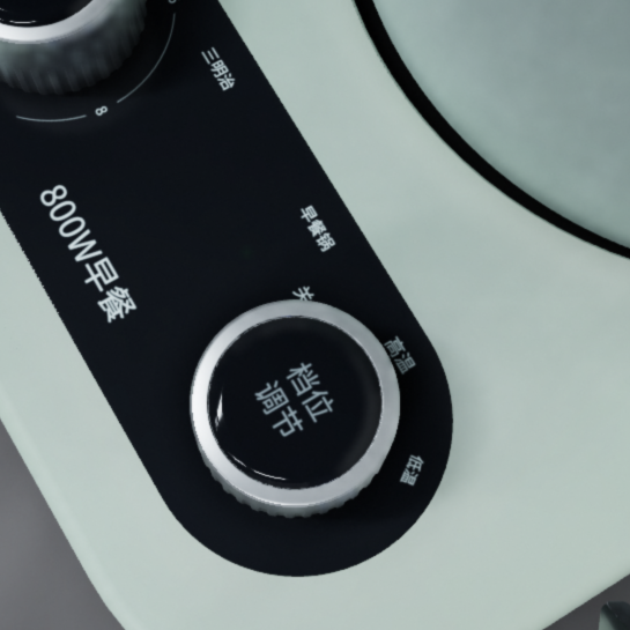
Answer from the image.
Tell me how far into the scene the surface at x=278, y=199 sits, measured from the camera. Approximately 21.3 centimeters
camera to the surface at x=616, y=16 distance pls Approximately 14.8 centimeters
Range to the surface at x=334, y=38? Approximately 22.0 centimeters
